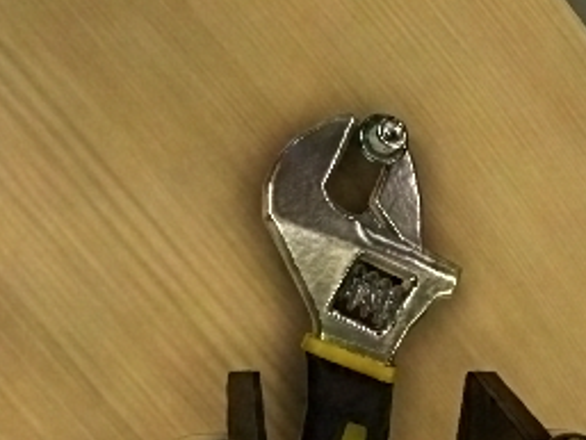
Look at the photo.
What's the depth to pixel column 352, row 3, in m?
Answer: about 0.206 m
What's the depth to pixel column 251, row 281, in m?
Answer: about 0.202 m
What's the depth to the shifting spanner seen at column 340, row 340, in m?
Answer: about 0.194 m
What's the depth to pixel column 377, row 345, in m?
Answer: about 0.195 m
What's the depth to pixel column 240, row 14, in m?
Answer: about 0.203 m
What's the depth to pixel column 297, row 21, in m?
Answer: about 0.204 m
